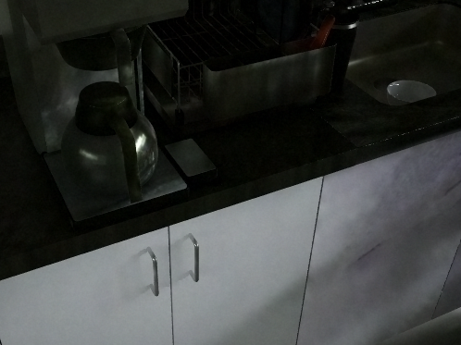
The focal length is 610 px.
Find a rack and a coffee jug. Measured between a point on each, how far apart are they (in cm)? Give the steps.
Rack: at (248, 92), depth ≈ 117.9 cm
Coffee jug: at (118, 166), depth ≈ 101.8 cm
Gap across the image ≈ 27.8 cm
Depth gap = 117.9 − 101.8 = 16.1 cm
Distance = √(gap across the image² + depth gap²) = √(27.8² + 16.1²) = 32.1 cm
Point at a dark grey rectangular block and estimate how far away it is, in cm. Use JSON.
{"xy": [190, 165], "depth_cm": 112.2}
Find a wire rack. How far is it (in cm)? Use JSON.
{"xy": [154, 57], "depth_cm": 128.1}
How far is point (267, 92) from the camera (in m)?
1.194
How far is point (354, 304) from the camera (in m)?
1.556
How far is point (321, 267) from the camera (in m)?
1.397
